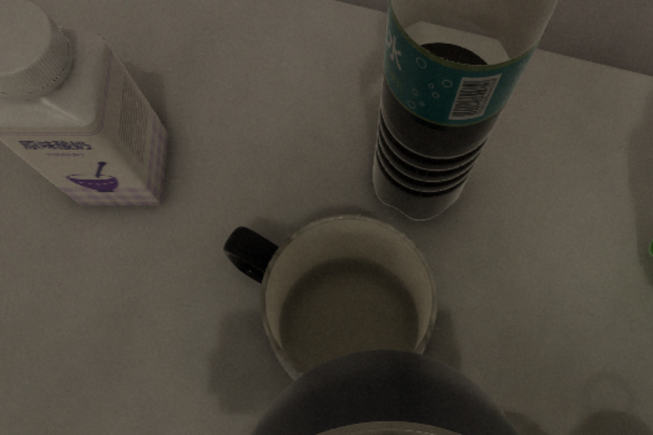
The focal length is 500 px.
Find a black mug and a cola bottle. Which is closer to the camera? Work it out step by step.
Black mug: pixel (380, 269), depth: about 31.9 cm
Cola bottle: pixel (446, 20), depth: about 16.7 cm
Compare the depths: 16.7 < 31.9
Closer to the camera: cola bottle
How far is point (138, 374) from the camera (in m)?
0.306
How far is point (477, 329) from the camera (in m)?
0.323
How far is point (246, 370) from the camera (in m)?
0.310
